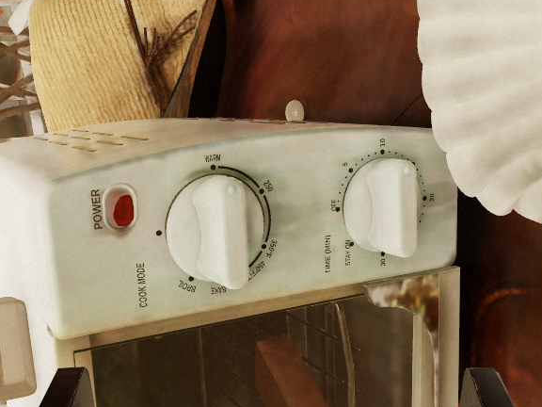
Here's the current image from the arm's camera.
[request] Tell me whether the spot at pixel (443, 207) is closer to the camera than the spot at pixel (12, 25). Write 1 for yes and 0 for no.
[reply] 1
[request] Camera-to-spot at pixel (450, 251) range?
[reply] around 317 millimetres
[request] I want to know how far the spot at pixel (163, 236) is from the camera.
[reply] around 254 millimetres
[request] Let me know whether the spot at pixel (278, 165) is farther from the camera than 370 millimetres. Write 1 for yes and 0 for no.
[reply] 0
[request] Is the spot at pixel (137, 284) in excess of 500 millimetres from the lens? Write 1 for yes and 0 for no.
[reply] 0
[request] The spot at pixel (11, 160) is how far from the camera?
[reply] around 326 millimetres
